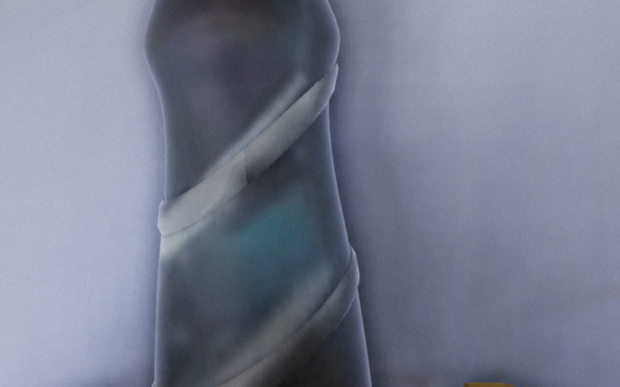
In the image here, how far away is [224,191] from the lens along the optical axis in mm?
77

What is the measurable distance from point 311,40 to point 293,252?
0.021 metres

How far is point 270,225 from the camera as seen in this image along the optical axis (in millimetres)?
78

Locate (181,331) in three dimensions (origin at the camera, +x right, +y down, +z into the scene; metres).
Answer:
(-0.013, 0.014, 0.080)

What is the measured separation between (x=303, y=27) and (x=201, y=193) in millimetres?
19

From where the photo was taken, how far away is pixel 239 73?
0.075 m

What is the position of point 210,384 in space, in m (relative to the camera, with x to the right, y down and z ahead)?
(-0.010, 0.019, 0.078)

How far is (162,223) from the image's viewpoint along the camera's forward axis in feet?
0.270

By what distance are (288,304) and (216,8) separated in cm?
3.0

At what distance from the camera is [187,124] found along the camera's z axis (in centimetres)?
7.9

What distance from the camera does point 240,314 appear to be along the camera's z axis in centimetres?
7.7

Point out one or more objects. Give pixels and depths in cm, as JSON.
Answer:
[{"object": "grey striped screwdriver", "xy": [240, 296], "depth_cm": 7.7}]

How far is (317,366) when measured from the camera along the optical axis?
0.079 metres

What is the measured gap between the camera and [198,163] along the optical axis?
78 millimetres
